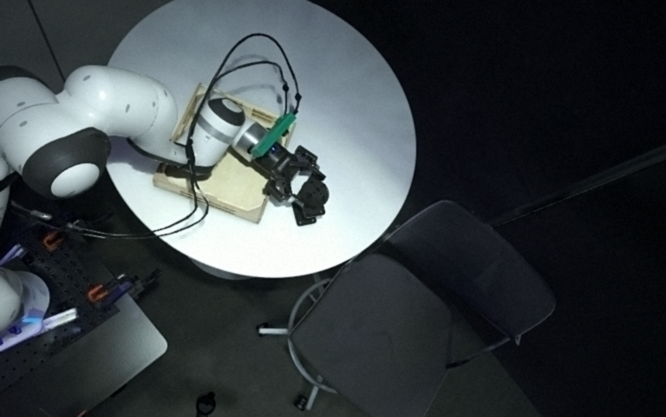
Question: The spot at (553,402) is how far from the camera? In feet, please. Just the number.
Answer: 7.5

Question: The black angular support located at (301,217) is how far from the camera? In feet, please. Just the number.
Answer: 4.0

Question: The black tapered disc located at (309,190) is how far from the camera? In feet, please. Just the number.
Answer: 3.5

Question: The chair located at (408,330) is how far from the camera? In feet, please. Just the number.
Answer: 5.0

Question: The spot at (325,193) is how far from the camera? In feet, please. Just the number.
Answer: 3.6

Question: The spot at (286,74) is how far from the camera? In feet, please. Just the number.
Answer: 4.4

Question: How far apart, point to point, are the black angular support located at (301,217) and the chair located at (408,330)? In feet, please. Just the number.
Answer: 2.0

